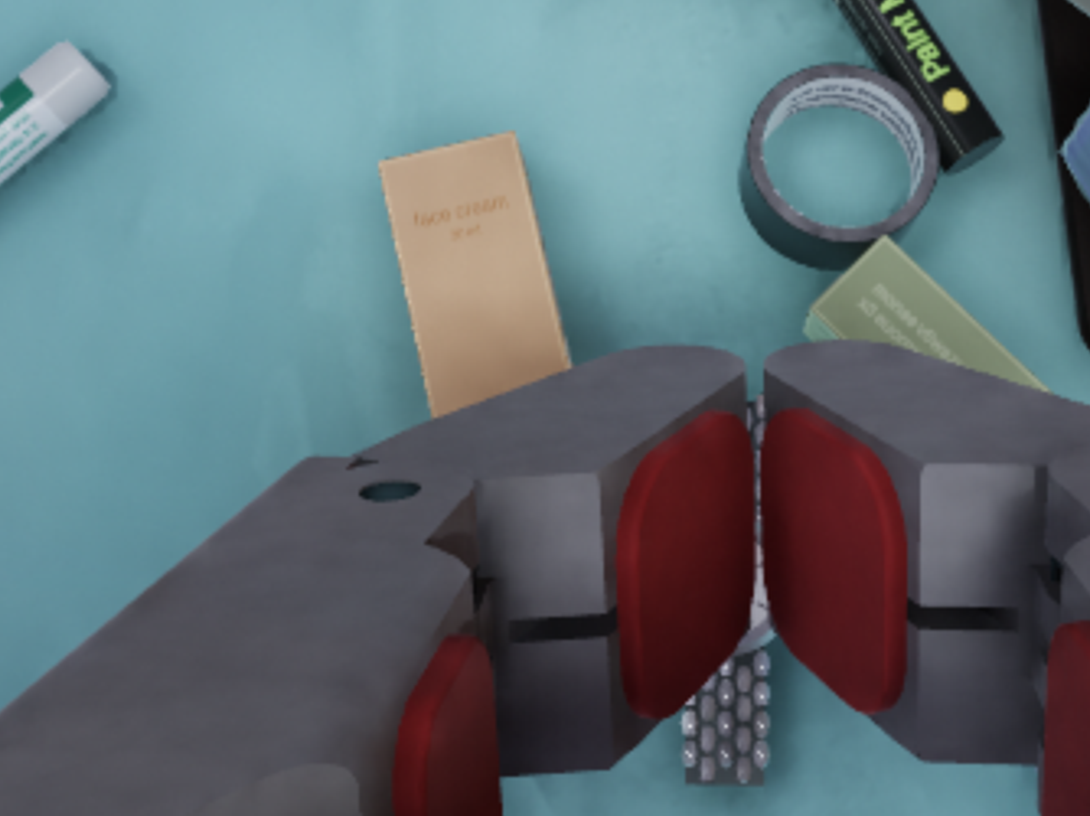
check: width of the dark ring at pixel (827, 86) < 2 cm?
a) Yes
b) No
b) No

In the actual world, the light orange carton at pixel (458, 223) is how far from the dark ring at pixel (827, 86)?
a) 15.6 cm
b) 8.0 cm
b) 8.0 cm

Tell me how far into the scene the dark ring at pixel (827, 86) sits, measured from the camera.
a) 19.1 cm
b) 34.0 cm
b) 34.0 cm

